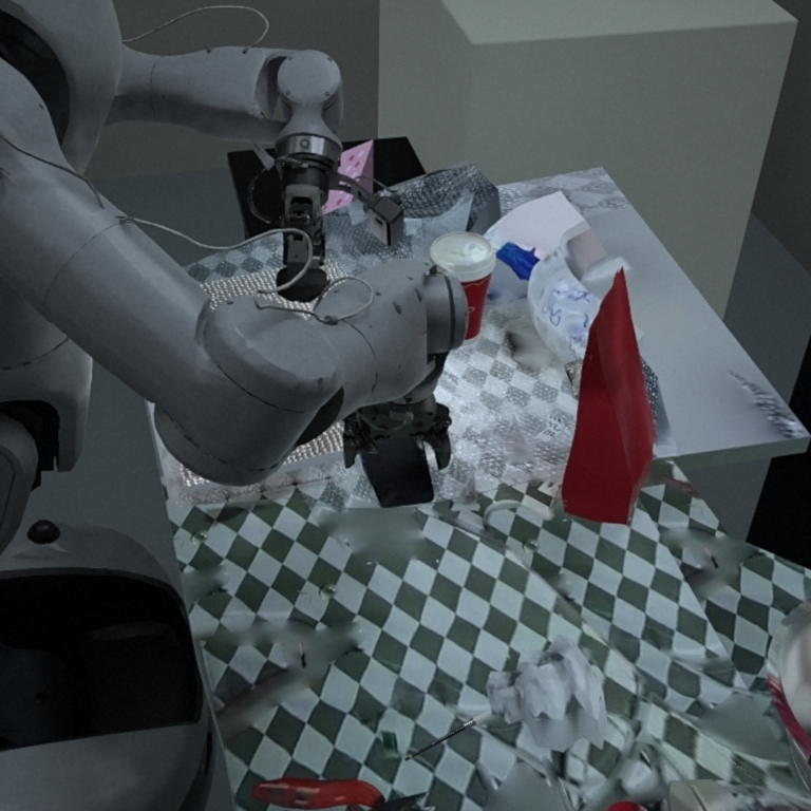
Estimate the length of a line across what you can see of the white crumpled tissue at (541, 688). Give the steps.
True size: about 9.6 cm
Endpoints: (519, 655), (577, 740)
Size in the image = sqrt((577 - 519)^2 + (740 - 655)^2) = 103 px
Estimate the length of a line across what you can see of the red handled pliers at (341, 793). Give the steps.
True size: about 15.0 cm
Endpoints: (251, 792), (426, 795)
Size in the image = sqrt((426 - 251)^2 + (795 - 792)^2) = 175 px
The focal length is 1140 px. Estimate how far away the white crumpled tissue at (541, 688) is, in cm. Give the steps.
Depth = focal length * true size / size in the image = 1140 * 9.6 / 103 = 106.3 cm
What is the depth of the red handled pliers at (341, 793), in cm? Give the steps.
Depth = focal length * true size / size in the image = 1140 * 15.0 / 175 = 97.7 cm
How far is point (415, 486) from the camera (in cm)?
127.4
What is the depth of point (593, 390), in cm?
115.3
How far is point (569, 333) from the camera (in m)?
1.463
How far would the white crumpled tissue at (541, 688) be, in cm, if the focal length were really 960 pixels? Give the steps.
Depth = focal length * true size / size in the image = 960 * 9.6 / 103 = 89.5 cm
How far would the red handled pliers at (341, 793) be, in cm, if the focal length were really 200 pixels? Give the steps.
Depth = focal length * true size / size in the image = 200 * 15.0 / 175 = 17.1 cm
